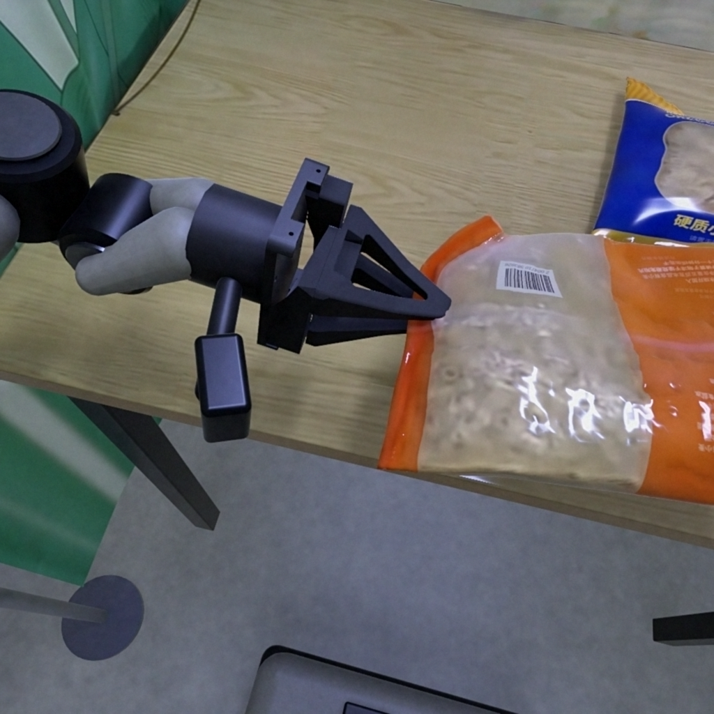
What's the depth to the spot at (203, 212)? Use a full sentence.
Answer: Looking through the camera, the spot at (203, 212) is about 28.7 cm away.
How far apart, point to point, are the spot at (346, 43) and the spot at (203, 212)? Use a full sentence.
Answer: The distance of the spot at (346, 43) from the spot at (203, 212) is about 46.1 cm.
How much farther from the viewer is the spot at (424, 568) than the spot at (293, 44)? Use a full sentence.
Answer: Along the optical axis, the spot at (424, 568) is offset behind the spot at (293, 44) by 43.8 cm.
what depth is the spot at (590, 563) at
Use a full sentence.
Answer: Seen from the camera, the spot at (590, 563) lies at a depth of 109.3 cm.
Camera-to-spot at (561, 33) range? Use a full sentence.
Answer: In camera coordinates, the spot at (561, 33) has a depth of 67.2 cm.
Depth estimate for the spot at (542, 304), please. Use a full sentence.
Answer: As far as I can tell, the spot at (542, 304) is 30.0 cm from the camera.
